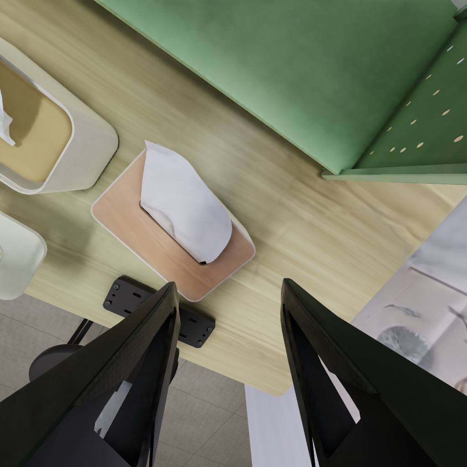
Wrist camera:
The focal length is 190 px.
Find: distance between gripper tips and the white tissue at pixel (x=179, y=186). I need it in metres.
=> around 0.146 meters
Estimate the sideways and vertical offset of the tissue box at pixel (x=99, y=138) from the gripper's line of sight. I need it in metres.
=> 0.158 meters left; 0.058 meters up
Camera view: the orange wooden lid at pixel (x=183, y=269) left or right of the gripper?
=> left
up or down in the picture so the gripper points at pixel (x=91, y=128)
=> up
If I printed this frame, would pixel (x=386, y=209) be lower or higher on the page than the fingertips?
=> higher
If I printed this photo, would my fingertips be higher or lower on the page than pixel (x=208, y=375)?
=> higher
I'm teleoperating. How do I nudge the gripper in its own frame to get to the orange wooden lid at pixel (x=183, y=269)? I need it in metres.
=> 0.060 meters left; 0.094 meters down; 0.129 meters forward
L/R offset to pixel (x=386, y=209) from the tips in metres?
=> 0.274 meters right
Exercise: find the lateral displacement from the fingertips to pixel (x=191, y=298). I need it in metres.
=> 0.052 meters left
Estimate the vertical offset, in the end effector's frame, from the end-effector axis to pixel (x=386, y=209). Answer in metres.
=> 0.054 meters down
